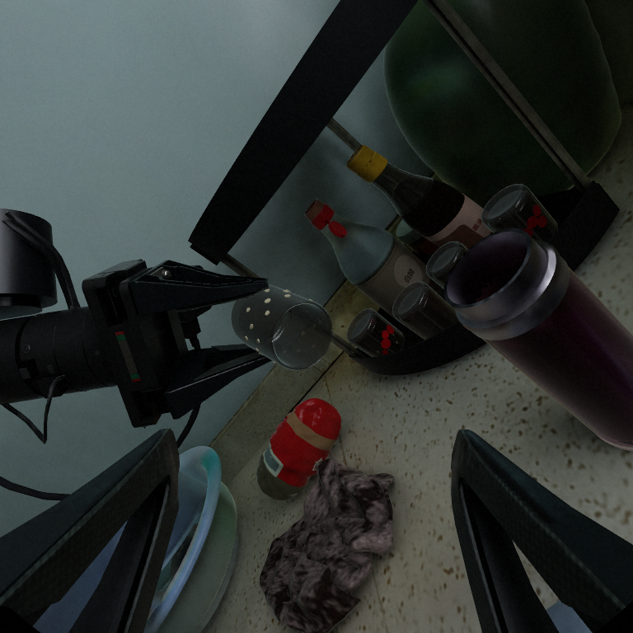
- How far should the end effector advance along its axis to be level with the small glass at (296,328)?
- 0.156m
- Forward gap along the gripper's pointing direction between gripper tips and the black corner rack at (363,42)?
- 0.286m
- Give me the side offset to the black corner rack at (363,42), measured from the fingertips.
- 0.038m right
- What's the approach distance from the fingertips to the grey brown cloth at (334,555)?
- 0.155m
- Robot self-check: advance 0.09m in gripper direction; still short of the spot at (457,302)?
- yes
- What is the fingertip distance to the spot at (538,19)?
- 0.426m
- Break down the path from the hand to the spot at (566,287) into its three gripper-frame parts.
- 0.128m right, then 0.005m up, then 0.099m forward
